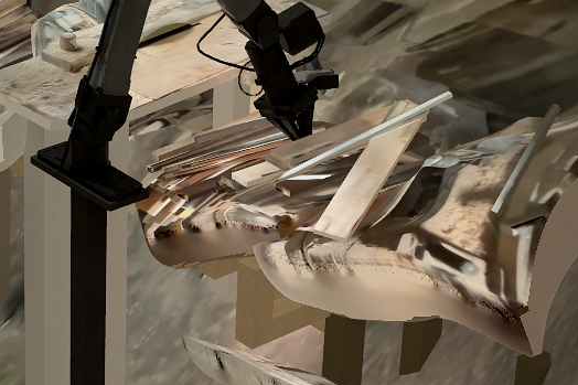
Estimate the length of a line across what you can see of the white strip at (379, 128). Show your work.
Real size ≈ 33.9 cm
Endpoints: (271, 183), (451, 93)
Size in the image = √((451 − 271)² + (183 − 93)²) = 201 px
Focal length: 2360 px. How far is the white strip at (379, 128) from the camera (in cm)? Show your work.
Depth = focal length × real size ÷ size in the image = 2360 × 33.9 ÷ 201 = 398.0 cm
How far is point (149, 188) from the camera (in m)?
4.010
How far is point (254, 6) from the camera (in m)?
3.810
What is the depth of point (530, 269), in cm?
356.0
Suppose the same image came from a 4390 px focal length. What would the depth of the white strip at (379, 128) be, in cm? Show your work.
Depth = focal length × real size ÷ size in the image = 4390 × 33.9 ÷ 201 = 740.4 cm
